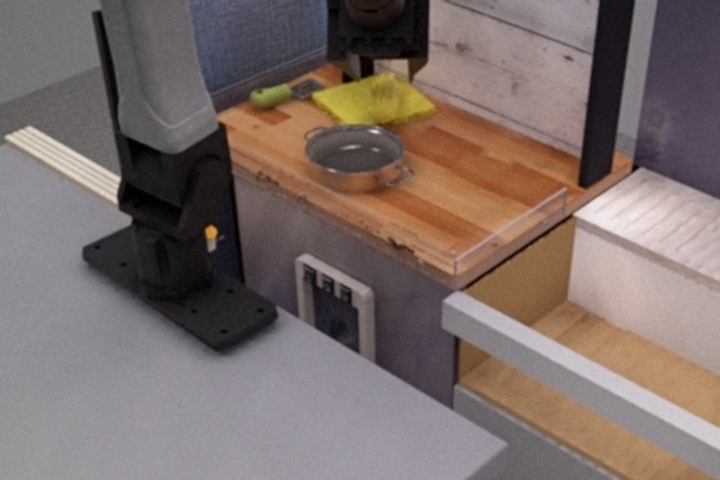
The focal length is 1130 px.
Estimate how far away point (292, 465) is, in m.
0.85
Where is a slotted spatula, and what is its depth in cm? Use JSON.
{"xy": [268, 98], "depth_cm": 126.7}
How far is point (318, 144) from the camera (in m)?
1.19
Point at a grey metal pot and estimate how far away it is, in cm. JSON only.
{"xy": [363, 167], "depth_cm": 118.1}
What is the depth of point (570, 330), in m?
1.18
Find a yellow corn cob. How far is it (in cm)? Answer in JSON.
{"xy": [385, 111], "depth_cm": 121.9}
